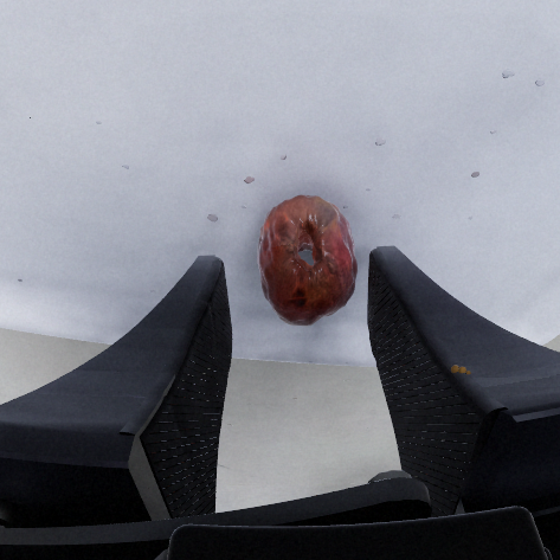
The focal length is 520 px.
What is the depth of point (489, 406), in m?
0.05
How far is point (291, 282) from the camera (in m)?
0.11
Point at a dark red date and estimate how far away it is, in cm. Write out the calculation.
Location: (327, 229)
Edges: (296, 195), (316, 321)
Apparent span = sqrt((316 - 296)^2 + (321 - 195)^2) = 128 px
Real span ≈ 2.8 cm
Distance = focal length * real span / apparent span = 520 * 2.8 / 128 = 11.4 cm
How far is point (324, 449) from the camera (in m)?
0.32
